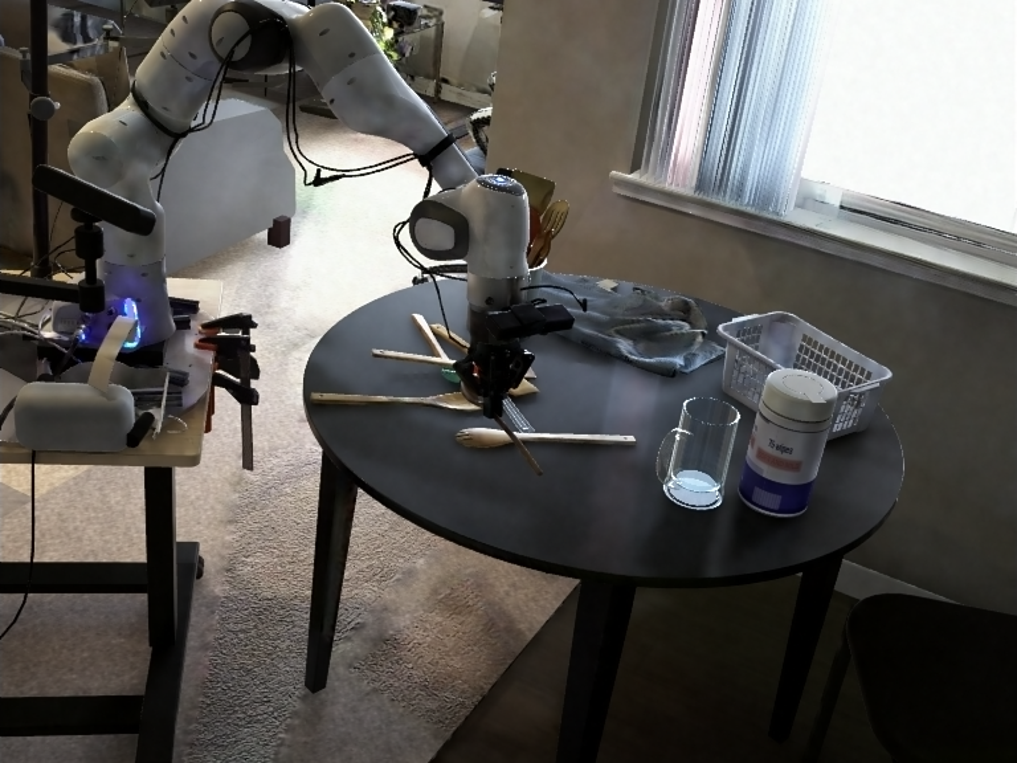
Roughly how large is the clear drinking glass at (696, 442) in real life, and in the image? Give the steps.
Physical size ≈ 17.0 cm
Endpoints: (684, 505), (706, 397)
Apparent size = √((706 − 684)² + (505 − 397)²) = 110 px
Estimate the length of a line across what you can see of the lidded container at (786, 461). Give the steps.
Physical size ≈ 11.0 cm
Endpoints: (747, 451), (818, 470)
Apparent size = √((818 − 747)² + (470 − 451)²) = 73 px
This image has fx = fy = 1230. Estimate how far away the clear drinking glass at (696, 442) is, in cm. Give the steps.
Depth = focal length × physical size / apparent size = 1230 × 17.0 / 110 = 190.1 cm
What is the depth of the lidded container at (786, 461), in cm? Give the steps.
Depth = focal length × physical size / apparent size = 1230 × 11.0 / 73 = 185.3 cm
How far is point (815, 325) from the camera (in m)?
2.826
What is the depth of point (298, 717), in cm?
244.8
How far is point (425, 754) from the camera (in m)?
2.402
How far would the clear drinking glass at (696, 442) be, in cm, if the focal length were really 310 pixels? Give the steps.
Depth = focal length × physical size / apparent size = 310 × 17.0 / 110 = 47.9 cm
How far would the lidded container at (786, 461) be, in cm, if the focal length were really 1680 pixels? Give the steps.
Depth = focal length × physical size / apparent size = 1680 × 11.0 / 73 = 253.2 cm
